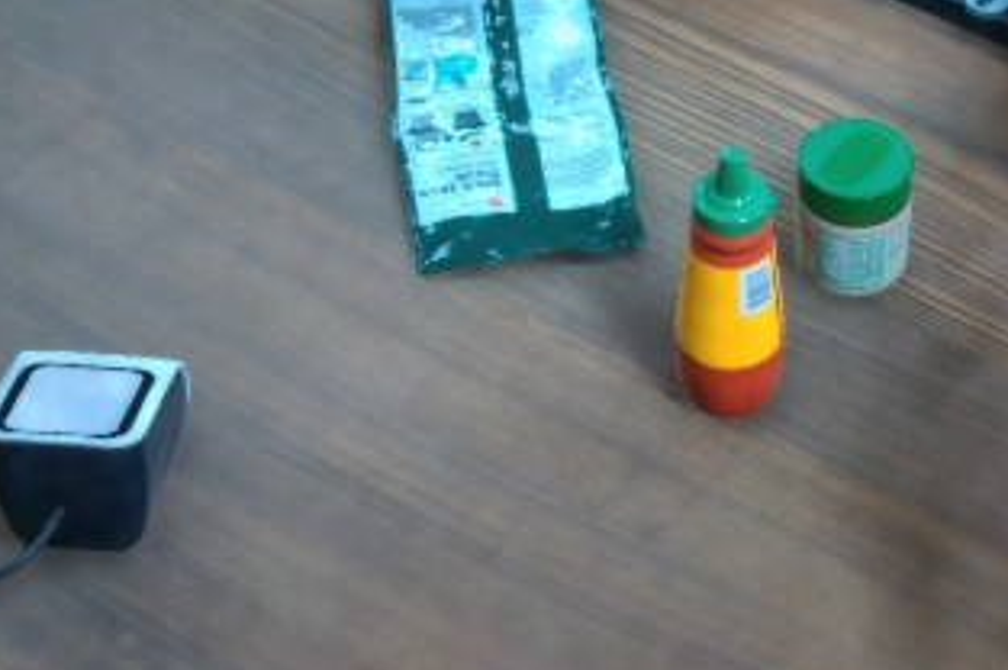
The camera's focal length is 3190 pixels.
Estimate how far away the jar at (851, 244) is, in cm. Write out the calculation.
Actual size: about 6.5 cm
Edges: (795, 239), (907, 249)
Size in pixels = sqrt((907 - 795)^2 + (249 - 239)^2) = 112 px
Distance = focal length * actual size / size in pixels = 3190 * 6.5 / 112 = 185.1 cm
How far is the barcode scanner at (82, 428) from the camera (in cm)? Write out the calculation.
Actual size: about 10.4 cm
Edges: (71, 547), (89, 354)
Size in pixels = sqrt((89 - 71)^2 + (547 - 354)^2) = 194 px
Distance = focal length * actual size / size in pixels = 3190 * 10.4 / 194 = 171.0 cm
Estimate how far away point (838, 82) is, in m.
2.00
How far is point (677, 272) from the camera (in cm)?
187.6
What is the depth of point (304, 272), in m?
1.87
